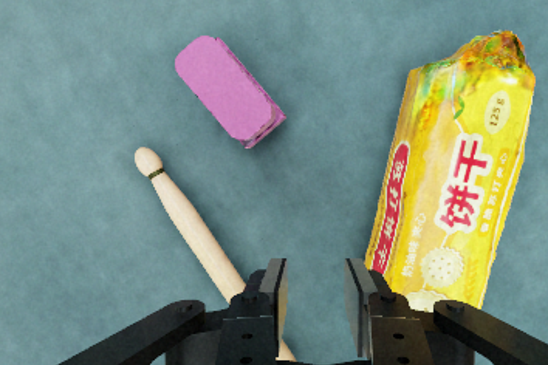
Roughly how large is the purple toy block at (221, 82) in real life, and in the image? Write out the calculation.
Real span ≈ 6.5 cm
Opposite edges: (189, 45), (266, 135)
Span in the image = √((266 - 189)² + (135 - 45)²) = 118 px
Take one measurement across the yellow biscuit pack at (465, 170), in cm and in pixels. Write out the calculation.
Real span ≈ 6.8 cm
Opposite edges: (390, 153), (516, 182)
Span in the image = √((516 - 390)² + (182 - 153)²) = 129 px
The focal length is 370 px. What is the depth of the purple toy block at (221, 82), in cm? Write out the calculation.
Depth = focal length · real span / span in the image = 370 · 6.5 / 118 = 20.4 cm
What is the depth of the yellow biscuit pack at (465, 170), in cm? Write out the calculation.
Depth = focal length · real span / span in the image = 370 · 6.8 / 129 = 19.5 cm
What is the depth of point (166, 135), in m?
0.242
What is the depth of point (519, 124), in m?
0.186
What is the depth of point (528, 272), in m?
0.248
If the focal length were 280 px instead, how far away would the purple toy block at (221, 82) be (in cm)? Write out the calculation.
Depth = focal length · real span / span in the image = 280 · 6.5 / 118 = 15.4 cm
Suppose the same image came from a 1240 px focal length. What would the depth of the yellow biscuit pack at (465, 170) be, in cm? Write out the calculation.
Depth = focal length · real span / span in the image = 1240 · 6.8 / 129 = 65.4 cm
